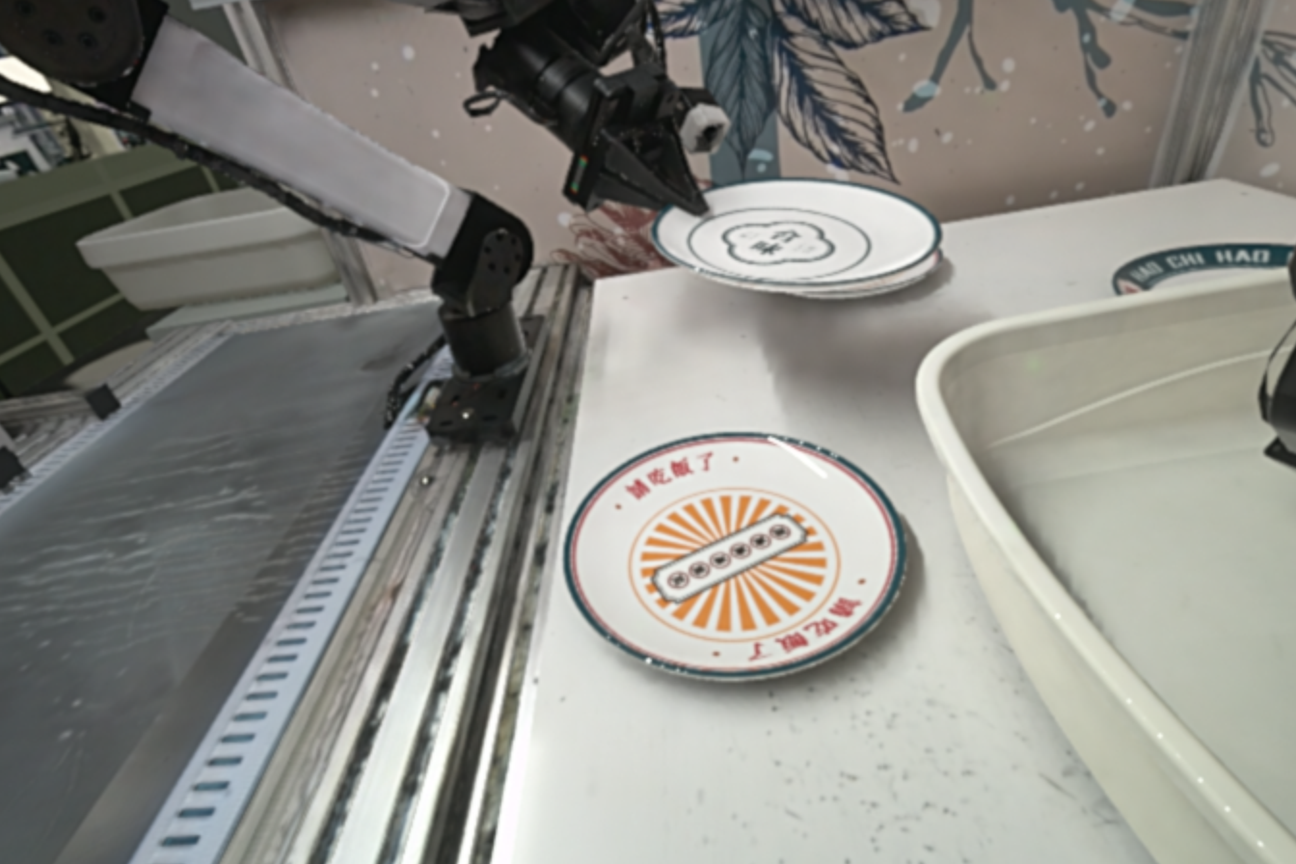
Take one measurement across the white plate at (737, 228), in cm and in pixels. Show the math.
Actual size ~ 17.7 cm
Edges: (652, 234), (942, 234)
Size in the image = 942 - 652 = 290 px
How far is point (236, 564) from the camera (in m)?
0.418
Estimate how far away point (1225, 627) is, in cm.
25.7
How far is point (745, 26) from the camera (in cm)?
68.5
